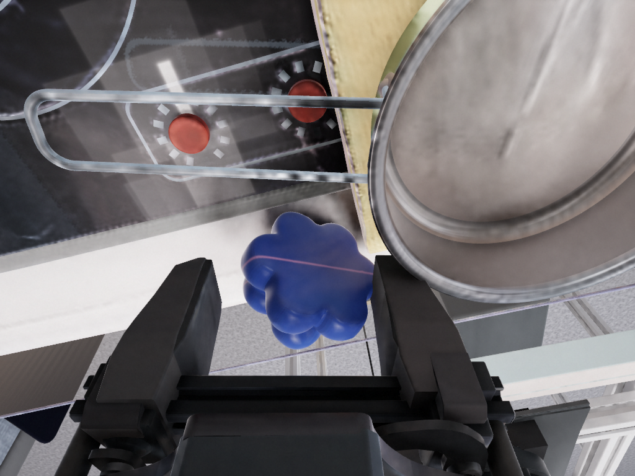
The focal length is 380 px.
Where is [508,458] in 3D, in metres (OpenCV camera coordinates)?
(0.040, 0.047, 0.080)

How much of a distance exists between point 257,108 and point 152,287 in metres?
0.090

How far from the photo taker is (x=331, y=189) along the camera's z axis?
13.1cm

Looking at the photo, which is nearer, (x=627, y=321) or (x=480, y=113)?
(x=480, y=113)

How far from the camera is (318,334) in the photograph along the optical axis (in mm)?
123

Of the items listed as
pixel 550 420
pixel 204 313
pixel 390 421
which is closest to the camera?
pixel 390 421

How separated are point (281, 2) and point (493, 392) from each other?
108 mm

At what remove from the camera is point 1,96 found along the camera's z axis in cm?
10.7

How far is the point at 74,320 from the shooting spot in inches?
6.58

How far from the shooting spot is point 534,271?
0.398 ft

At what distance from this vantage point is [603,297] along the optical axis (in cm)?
114.3

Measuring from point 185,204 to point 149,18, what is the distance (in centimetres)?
5.6

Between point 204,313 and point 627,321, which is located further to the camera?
point 627,321

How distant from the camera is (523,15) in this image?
0.313 ft

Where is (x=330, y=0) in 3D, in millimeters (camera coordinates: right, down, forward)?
(3, -58, 92)

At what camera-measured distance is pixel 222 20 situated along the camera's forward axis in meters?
0.099

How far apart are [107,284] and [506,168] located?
156 millimetres

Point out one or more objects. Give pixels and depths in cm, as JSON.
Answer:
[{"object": "blue grapes", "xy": [309, 287], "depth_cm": 11.4}]
